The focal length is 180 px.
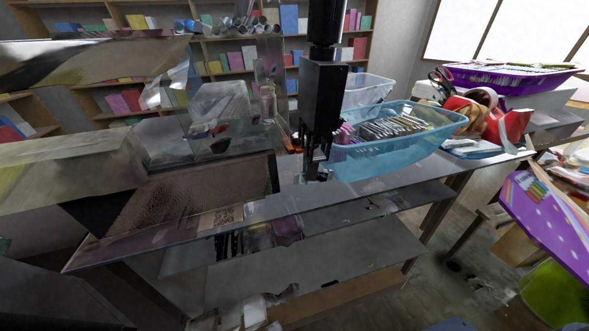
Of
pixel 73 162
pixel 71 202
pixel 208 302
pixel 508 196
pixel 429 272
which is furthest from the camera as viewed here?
pixel 429 272

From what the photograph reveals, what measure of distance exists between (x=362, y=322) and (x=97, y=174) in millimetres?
1348

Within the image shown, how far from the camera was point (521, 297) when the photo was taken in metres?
1.09

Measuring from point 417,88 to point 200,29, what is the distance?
0.88m

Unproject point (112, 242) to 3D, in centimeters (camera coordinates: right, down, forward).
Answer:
(-32.9, 13.8, 32.9)

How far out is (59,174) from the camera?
0.24 meters

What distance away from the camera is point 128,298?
45.5 centimetres

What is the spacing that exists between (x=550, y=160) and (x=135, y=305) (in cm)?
207.0

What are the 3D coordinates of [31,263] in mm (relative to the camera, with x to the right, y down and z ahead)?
(-472, 176, 328)

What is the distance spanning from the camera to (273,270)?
852 mm

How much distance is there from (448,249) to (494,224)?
0.83 meters

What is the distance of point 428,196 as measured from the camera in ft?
2.29

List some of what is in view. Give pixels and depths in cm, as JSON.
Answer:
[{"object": "yellow-green box", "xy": [95, 154], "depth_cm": 24.1}, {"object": "translucent blue plastic container", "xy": [388, 155], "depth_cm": 40.0}]

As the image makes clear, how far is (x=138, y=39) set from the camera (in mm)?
231

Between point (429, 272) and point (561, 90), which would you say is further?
point (429, 272)

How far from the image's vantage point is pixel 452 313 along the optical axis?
1.05 meters

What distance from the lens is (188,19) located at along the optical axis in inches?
9.56

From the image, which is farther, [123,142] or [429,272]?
[429,272]
